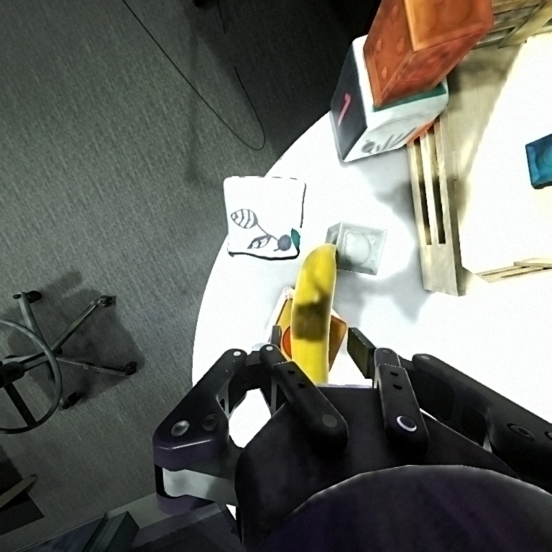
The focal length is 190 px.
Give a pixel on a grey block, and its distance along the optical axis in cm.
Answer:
(355, 246), 22.2 cm

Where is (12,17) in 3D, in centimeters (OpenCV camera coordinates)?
(-120.7, -118.4, 88.5)

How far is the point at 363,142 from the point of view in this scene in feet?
0.69

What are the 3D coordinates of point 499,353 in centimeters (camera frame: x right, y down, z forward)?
(34.0, 11.8, 29.4)

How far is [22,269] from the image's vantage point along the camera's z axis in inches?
40.62

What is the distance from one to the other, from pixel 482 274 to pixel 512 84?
0.24m

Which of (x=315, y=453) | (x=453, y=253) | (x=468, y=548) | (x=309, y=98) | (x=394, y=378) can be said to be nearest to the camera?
(x=468, y=548)

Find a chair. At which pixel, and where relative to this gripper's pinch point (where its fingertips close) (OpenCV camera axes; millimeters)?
(51, 361), offset (-921, 287, 599)

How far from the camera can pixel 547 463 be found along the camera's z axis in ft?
0.20

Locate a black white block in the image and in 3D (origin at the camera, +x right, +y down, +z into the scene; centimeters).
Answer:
[353, 100], at (7.8, -17.7, 19.5)

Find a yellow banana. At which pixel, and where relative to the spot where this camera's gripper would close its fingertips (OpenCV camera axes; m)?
(305, 347), offset (-0.006, 0.012, 0.003)

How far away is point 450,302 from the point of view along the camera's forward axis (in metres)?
0.28

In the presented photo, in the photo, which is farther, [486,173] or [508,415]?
[486,173]

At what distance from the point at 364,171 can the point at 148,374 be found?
4.559ft

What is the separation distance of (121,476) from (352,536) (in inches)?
76.08

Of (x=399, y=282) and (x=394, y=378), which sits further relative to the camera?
(x=399, y=282)

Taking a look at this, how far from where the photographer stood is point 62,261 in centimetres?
102.5

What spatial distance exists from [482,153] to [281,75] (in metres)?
1.05

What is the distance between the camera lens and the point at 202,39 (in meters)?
0.89

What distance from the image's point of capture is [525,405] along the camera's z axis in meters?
0.30

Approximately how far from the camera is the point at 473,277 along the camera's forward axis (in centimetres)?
22.6
